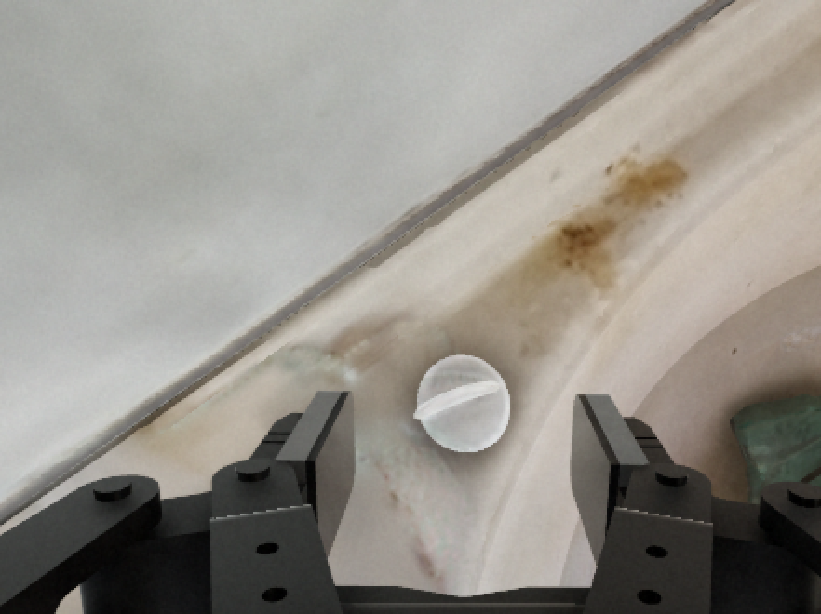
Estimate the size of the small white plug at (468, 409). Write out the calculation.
True span ≈ 2.5 cm
Edge pixels: (430, 370), (498, 439)
Span in pixels = sqrt((498 - 430)^2 + (439 - 370)^2) = 97 px
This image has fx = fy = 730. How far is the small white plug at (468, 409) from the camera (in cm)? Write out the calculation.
Distance = focal length * true span / span in pixels = 730 * 2.5 / 97 = 18.8 cm
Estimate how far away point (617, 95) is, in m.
0.196
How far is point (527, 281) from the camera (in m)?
0.209
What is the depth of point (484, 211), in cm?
19.3
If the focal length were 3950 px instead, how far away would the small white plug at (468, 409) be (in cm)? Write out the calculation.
Distance = focal length * true span / span in pixels = 3950 * 2.5 / 97 = 101.8 cm
